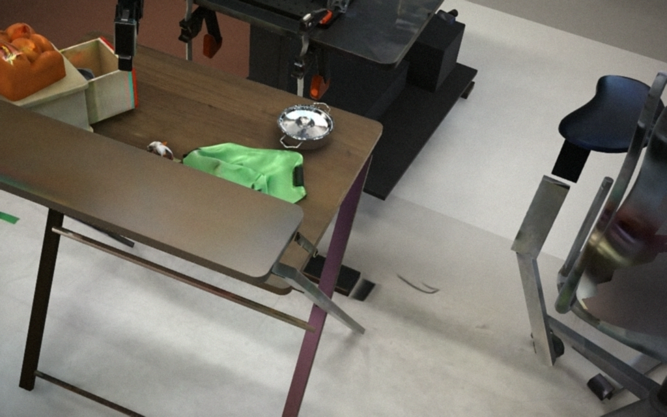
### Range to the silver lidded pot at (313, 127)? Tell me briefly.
Estimated at 4.6 ft.

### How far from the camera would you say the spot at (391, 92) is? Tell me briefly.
Roughly 7.9 ft.

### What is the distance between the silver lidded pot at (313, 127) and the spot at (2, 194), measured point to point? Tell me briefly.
Close to 4.0 ft.

